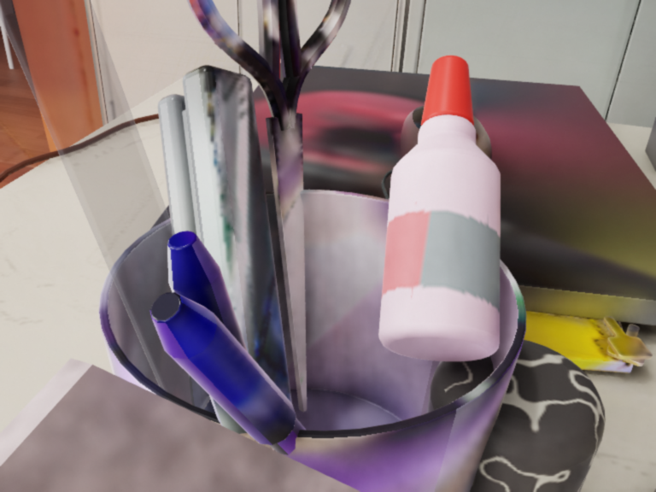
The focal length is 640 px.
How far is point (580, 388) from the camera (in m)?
0.186
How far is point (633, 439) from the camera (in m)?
0.261
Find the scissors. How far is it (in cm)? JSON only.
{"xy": [289, 131], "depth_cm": 22.1}
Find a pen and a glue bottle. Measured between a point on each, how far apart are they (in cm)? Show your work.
Pen: at (192, 325), depth ~ 9.3 cm
Glue bottle: at (436, 205), depth ~ 17.5 cm
Difference across the image ~ 5.4 cm
Depth difference = 17.5 - 9.3 = 8.2 cm
Total distance = sqrt(difference across the image**2 + depth difference**2) = sqrt(5.4**2 + 8.2**2) = 9.8 cm
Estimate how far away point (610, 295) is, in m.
0.306
